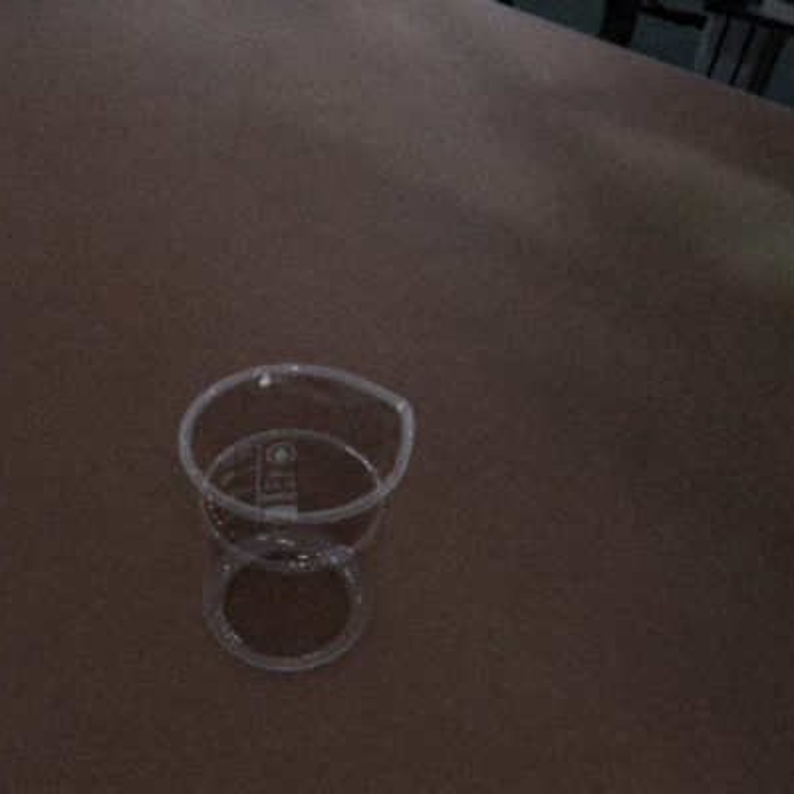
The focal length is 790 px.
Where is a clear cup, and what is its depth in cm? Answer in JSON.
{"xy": [318, 540], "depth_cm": 15.8}
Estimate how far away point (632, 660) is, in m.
0.203
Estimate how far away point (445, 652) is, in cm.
20.0
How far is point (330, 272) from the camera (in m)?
0.335
